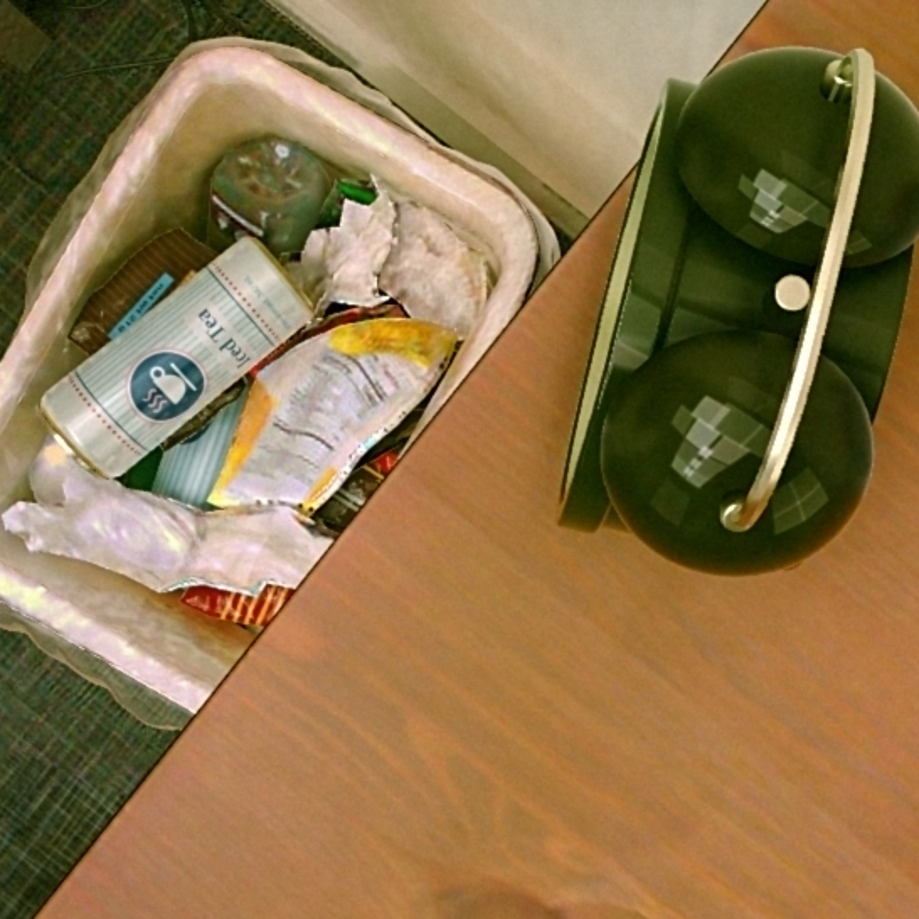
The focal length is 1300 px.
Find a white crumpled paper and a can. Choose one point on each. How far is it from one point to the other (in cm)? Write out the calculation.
White crumpled paper: at (132, 524), depth ≈ 72.0 cm
Can: at (212, 342), depth ≈ 66.9 cm
Gap across the image ≈ 11.2 cm
Depth gap = 72.0 - 66.9 = 5.1 cm
Total distance = sqrt(gap across the image^2 + depth gap^2) = sqrt(11.2^2 + 5.1^2) = 12.3 cm
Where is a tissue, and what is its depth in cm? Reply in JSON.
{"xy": [330, 270], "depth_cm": 72.8}
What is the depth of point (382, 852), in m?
0.33
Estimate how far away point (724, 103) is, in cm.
22.4
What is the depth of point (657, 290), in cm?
22.8
